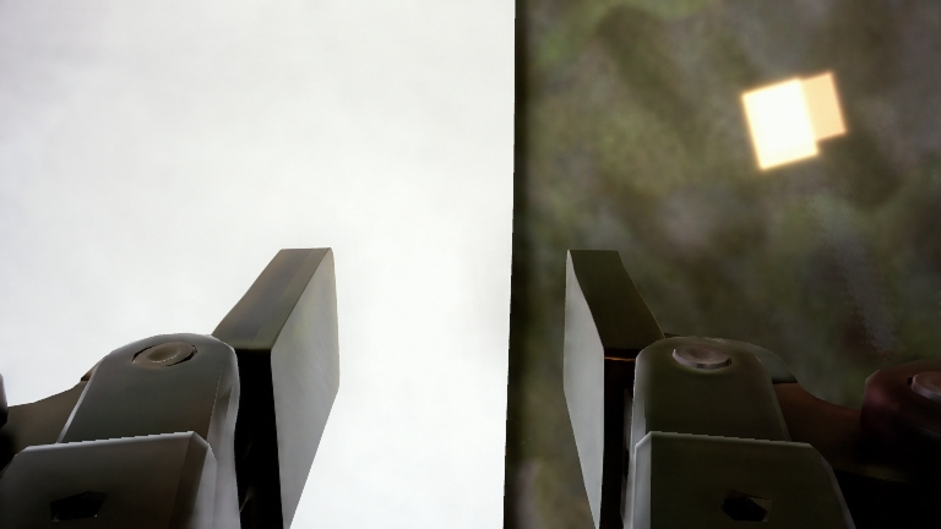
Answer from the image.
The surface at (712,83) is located 2.4 in from the end effector's fingertips.
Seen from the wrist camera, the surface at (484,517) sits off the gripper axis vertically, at 1.7 in down.
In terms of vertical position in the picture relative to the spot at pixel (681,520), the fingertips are further up.
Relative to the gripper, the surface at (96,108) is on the left.
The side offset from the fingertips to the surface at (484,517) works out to 0.2 in right.
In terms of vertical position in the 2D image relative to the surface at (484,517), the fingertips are further up.
